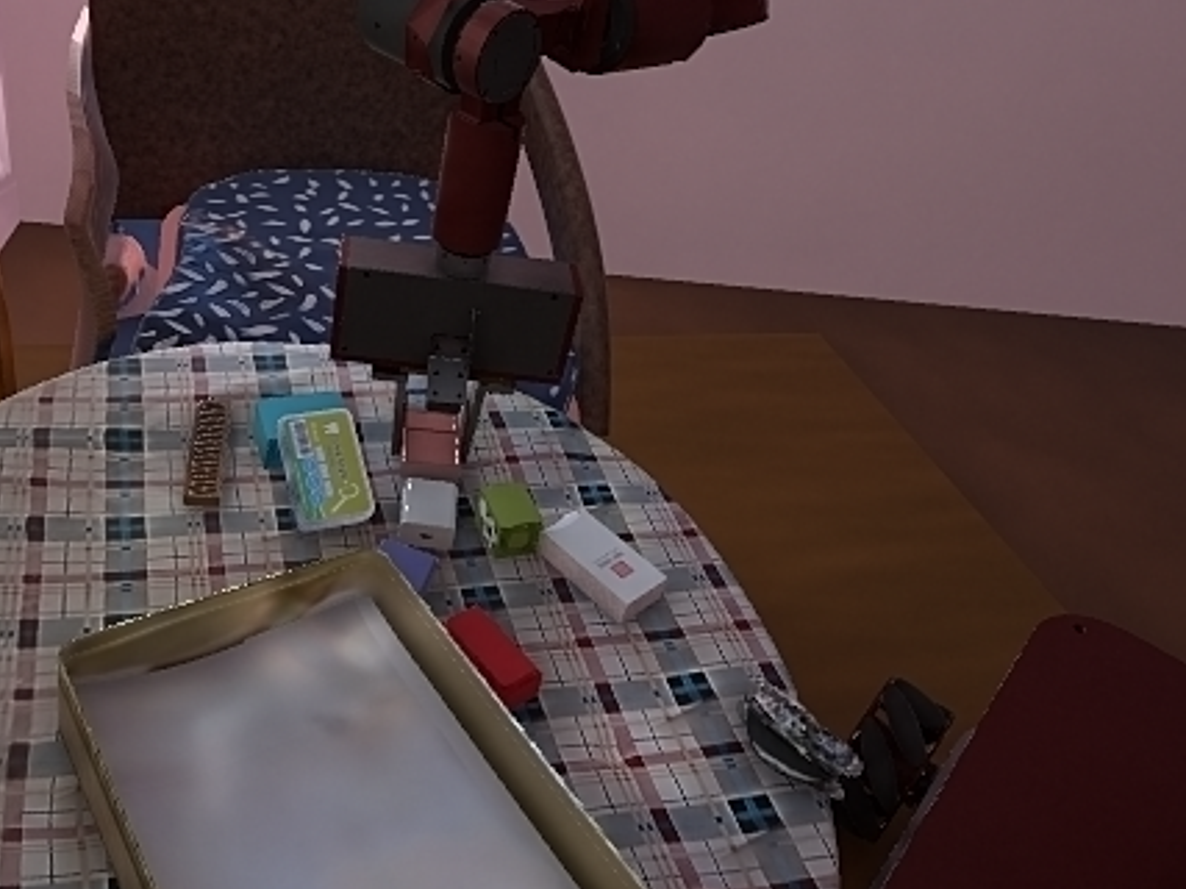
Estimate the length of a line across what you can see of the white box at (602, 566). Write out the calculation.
Real size ≈ 8.3 cm
Edges: (553, 525), (649, 605)
Apparent size = sqrt((649 - 553)^2 + (605 - 525)^2) = 125 px
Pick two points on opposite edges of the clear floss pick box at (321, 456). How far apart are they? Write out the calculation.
Real size ≈ 8.4 cm
Edges: (311, 411), (338, 527)
Apparent size = sqrt((338 - 311)^2 + (527 - 411)^2) = 119 px
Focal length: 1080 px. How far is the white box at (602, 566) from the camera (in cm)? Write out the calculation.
Distance from the camera = focal length * real size / apparent size = 1080 * 8.3 / 125 = 71.7 cm
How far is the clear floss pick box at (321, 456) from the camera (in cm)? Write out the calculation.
Distance from the camera = focal length * real size / apparent size = 1080 * 8.4 / 119 = 76.2 cm
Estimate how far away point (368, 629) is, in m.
0.653
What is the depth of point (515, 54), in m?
0.624
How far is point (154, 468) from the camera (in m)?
0.760
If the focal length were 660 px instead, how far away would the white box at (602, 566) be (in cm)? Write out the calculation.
Distance from the camera = focal length * real size / apparent size = 660 * 8.3 / 125 = 43.8 cm
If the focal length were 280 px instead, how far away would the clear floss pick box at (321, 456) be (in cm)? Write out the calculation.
Distance from the camera = focal length * real size / apparent size = 280 * 8.4 / 119 = 19.8 cm
